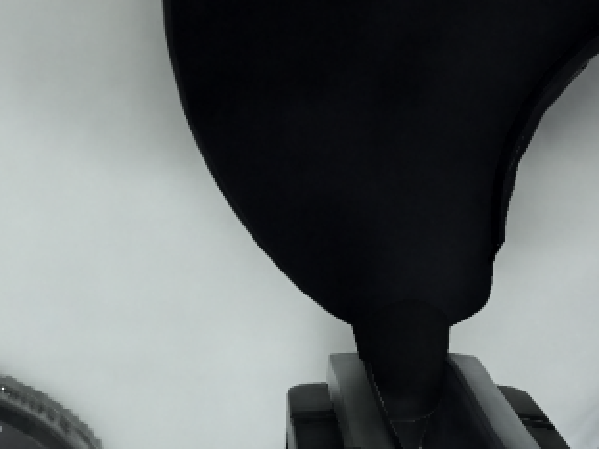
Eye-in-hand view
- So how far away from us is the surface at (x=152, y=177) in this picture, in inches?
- 6.9 inches.
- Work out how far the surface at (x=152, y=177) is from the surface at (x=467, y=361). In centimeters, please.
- 5.9 centimeters.
